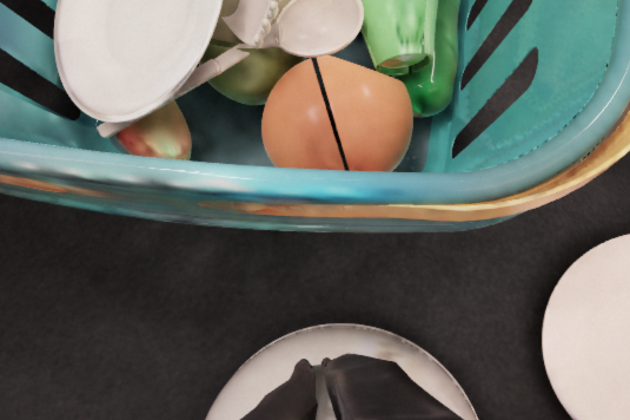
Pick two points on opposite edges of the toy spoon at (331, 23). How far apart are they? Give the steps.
Actual size ≈ 3.4 cm
Edge pixels: (280, 12), (360, 29)
Size in the image = √((360 - 280)² + (29 - 12)²) = 82 px
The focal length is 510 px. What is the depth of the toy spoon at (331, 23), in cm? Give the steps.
Depth = focal length × actual size / size in the image = 510 × 3.4 / 82 = 21.1 cm
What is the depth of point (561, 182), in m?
0.113
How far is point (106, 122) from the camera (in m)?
0.221
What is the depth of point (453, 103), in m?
0.240
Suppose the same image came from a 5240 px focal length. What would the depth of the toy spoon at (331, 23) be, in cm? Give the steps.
Depth = focal length × actual size / size in the image = 5240 × 3.4 / 82 = 217.3 cm
